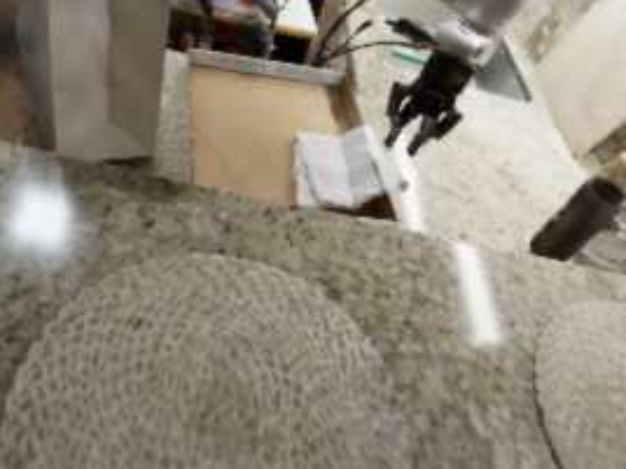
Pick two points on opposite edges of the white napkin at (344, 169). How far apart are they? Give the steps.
True size ≈ 16.7 cm
Edge pixels: (292, 173), (391, 166)
Size in pixels = sqrt((391 - 292)^2 + (173 - 166)^2) = 99 px
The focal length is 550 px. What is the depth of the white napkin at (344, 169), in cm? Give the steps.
Distance from the camera = focal length * true size / size in pixels = 550 * 16.7 / 99 = 92.8 cm
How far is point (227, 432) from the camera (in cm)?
50.3
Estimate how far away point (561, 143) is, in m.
1.278
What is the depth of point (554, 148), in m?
1.254
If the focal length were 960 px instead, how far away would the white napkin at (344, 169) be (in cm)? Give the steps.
Distance from the camera = focal length * true size / size in pixels = 960 * 16.7 / 99 = 161.9 cm
